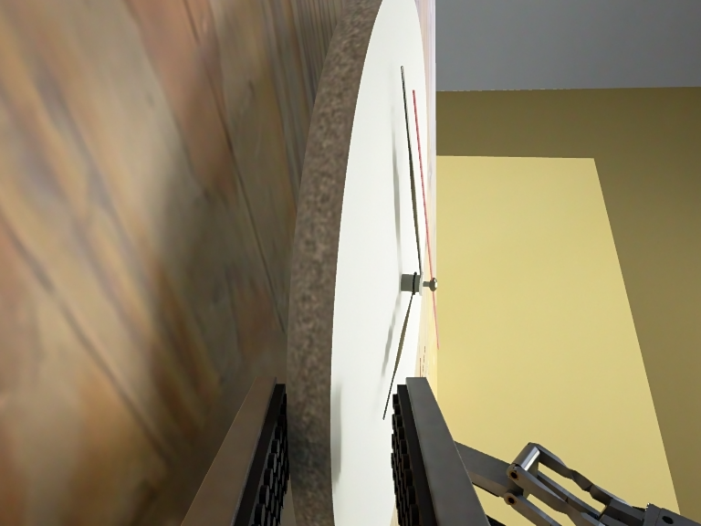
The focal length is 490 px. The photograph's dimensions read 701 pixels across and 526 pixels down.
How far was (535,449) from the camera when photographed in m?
0.301

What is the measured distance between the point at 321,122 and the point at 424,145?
16.1 cm

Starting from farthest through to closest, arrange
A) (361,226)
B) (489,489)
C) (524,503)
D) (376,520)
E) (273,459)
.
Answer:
(489,489), (524,503), (376,520), (361,226), (273,459)

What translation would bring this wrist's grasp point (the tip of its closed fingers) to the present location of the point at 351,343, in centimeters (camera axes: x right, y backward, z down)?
(0.2, -0.3, -1.8)

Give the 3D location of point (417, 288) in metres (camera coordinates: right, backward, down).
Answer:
(0.026, -0.186, 0.010)

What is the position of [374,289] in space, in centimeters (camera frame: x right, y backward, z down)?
(0.7, -13.2, 0.7)

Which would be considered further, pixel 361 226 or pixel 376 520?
pixel 376 520

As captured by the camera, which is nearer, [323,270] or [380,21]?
[323,270]

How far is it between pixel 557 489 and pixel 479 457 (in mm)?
49

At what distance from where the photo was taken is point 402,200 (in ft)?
0.584

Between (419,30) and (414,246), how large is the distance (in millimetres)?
92

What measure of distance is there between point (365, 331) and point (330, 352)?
1.28 inches

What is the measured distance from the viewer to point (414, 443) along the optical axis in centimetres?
8.4

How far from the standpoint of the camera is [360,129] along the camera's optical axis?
0.102 meters

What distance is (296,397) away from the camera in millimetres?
94

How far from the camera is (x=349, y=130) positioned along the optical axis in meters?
0.096

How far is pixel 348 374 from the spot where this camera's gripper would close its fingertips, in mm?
12

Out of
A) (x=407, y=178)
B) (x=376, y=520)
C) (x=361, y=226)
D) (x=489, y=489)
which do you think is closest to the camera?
(x=361, y=226)

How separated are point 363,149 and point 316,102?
0.048ft

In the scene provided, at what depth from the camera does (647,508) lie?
268mm

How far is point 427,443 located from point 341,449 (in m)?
0.028

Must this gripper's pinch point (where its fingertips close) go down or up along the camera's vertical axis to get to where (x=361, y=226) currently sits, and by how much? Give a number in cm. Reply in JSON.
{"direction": "up", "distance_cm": 4.4}

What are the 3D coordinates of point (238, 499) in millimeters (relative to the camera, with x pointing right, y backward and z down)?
(-16, -70, 34)

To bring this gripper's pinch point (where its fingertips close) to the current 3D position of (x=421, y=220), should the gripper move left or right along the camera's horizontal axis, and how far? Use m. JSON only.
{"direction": "right", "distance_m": 0.039}

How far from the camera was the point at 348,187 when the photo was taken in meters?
0.095

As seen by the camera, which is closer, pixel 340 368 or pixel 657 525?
pixel 340 368

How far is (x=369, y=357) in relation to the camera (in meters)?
0.130
